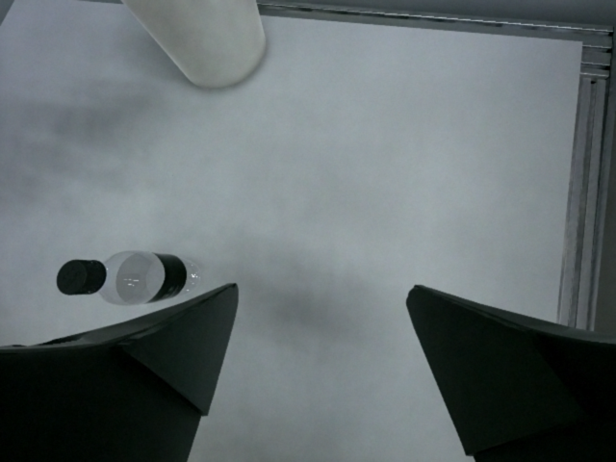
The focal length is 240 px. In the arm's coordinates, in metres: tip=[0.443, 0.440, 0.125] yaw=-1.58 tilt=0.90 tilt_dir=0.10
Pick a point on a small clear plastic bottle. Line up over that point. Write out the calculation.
Small clear plastic bottle: pixel (126, 287)
Where the gripper would land: (334, 278)
Error right in the picture ≈ -0.197 m
Error up in the picture ≈ -0.008 m
Picture right, in the arm's axes = (cos(yaw), sin(yaw)) = (cos(-1.58), sin(-1.58)) = (-0.009, -1.000)
Picture up, in the arm's axes = (-sin(yaw), cos(yaw)) = (1.000, -0.009)
Move = error right · picture right + error up · picture up = -0.197 · (-0.009, -1.000) + (-0.008) · (1.000, -0.009) = (-0.006, 0.197) m
Goal = tip + move = (0.443, 0.440) + (-0.006, 0.197) = (0.437, 0.637) m
Distance to move = √((-0.006)² + 0.197²) = 0.197 m
Lined up to begin with (within 0.02 m)? 0.197 ≥ 0.02, so no
